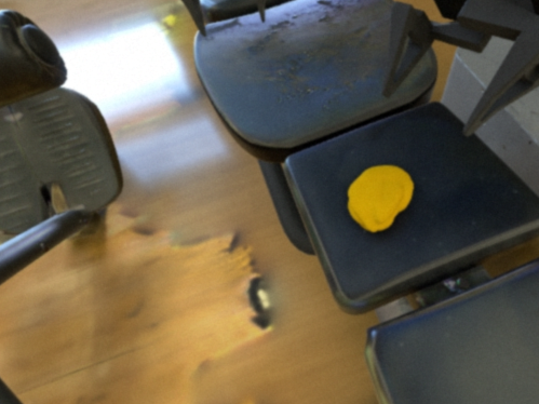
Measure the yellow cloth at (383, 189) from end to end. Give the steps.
True size ≈ 7.7 cm
Edge pixels: (356, 221), (401, 169)
Size in the image = √((401 - 356)² + (221 - 169)²) = 69 px
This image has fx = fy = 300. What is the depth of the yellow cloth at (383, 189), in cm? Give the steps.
Distance = focal length × true size / size in the image = 300 × 7.7 / 69 = 33.5 cm
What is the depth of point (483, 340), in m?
0.247
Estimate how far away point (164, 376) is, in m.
0.687
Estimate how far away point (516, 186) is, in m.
0.325
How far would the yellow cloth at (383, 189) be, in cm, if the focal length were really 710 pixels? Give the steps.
Distance = focal length × true size / size in the image = 710 × 7.7 / 69 = 79.2 cm
